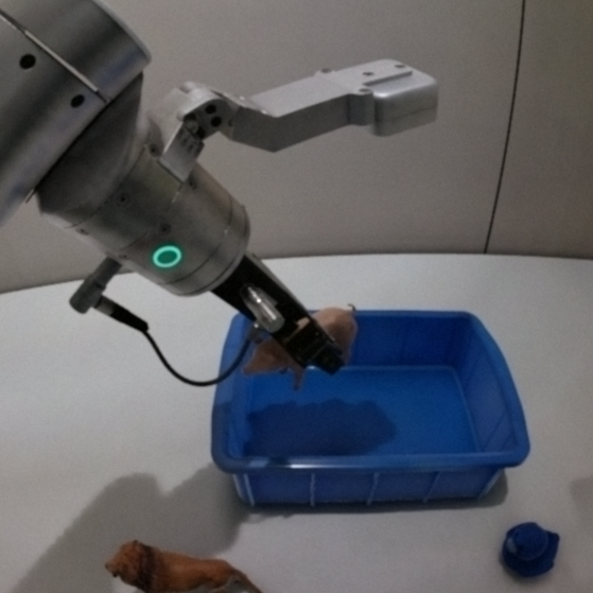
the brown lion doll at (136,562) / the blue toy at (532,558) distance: 11.2 in
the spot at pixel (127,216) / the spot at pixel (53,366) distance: 16.3 in
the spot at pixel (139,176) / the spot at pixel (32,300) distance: 22.5 in
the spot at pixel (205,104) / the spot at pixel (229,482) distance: 12.0 in
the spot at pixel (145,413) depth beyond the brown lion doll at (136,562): 7.5 in
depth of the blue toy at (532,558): 10.4 in
